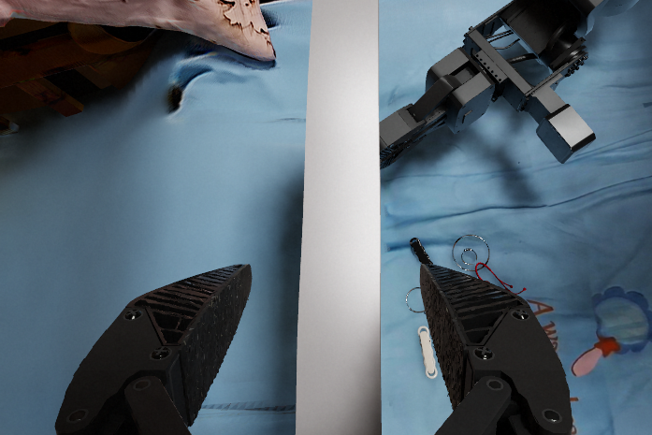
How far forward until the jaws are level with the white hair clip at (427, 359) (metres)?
0.268 metres.

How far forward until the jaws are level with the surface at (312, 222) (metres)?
0.039 metres.

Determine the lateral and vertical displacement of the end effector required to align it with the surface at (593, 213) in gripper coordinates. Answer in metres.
Right 0.284 metres, down 0.096 metres.

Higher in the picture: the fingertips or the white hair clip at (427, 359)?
The fingertips.

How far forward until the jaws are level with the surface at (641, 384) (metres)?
0.211 metres.

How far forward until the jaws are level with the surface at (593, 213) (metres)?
0.328 metres.

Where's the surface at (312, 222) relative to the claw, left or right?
Left.

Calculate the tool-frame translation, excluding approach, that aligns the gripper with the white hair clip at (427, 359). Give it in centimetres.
Right 8.8 centimetres, down 25.2 centimetres.

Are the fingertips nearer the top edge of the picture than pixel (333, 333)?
Yes.

